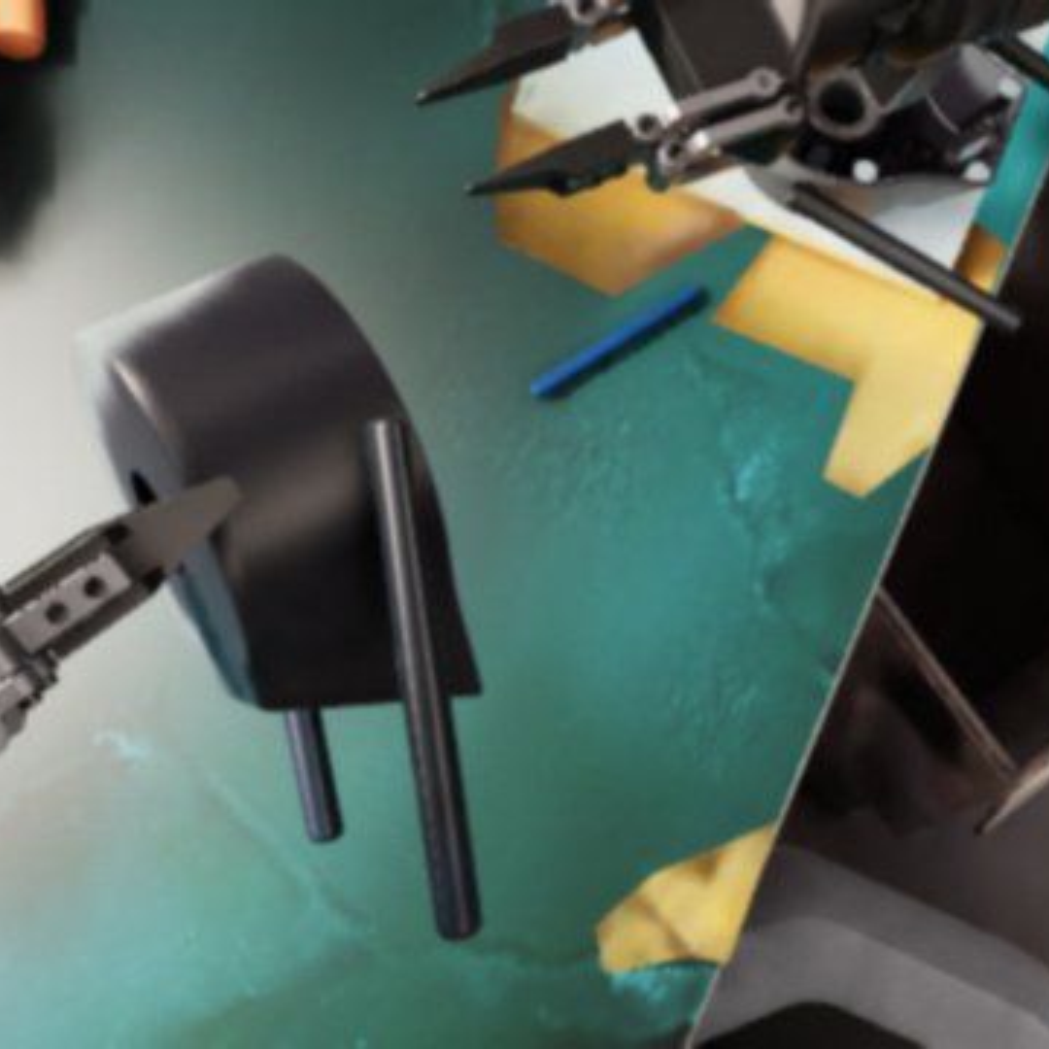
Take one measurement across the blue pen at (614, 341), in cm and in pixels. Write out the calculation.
Actual size ≈ 10.7 cm
Edge pixels: (532, 393), (704, 286)
Size in pixels = sqrt((704 - 532)^2 + (393 - 286)^2) = 203 px
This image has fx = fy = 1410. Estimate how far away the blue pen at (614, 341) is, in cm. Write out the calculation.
Distance from the camera = focal length * actual size / size in pixels = 1410 * 10.7 / 203 = 74.3 cm
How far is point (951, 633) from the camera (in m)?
1.470
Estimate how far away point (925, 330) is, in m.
0.752
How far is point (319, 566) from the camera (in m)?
0.380
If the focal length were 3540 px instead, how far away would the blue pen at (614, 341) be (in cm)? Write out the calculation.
Distance from the camera = focal length * actual size / size in pixels = 3540 * 10.7 / 203 = 186.6 cm
